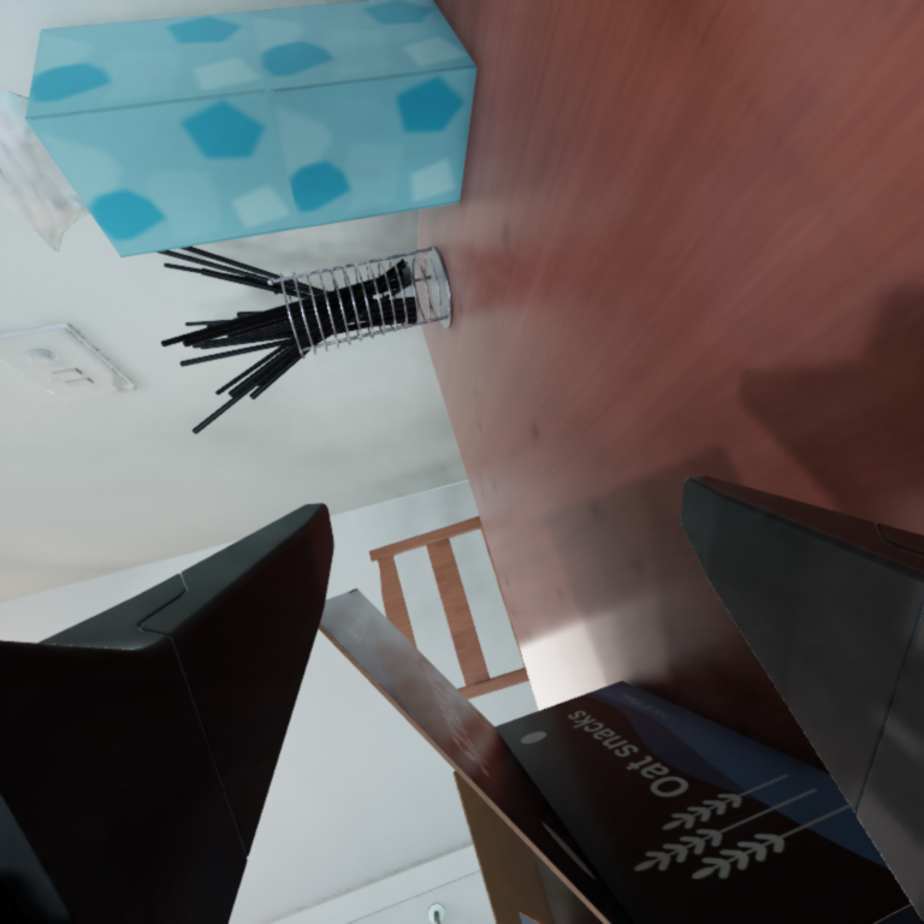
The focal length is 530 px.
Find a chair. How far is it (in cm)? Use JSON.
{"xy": [462, 620], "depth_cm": 129.0}
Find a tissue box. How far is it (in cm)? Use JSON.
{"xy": [367, 80], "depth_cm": 31.5}
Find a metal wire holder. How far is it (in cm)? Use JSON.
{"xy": [443, 312], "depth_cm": 57.4}
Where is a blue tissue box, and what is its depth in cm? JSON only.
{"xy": [208, 141], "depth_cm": 32.2}
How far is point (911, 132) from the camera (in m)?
0.11
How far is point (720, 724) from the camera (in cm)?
24.1
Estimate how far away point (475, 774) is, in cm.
12.6
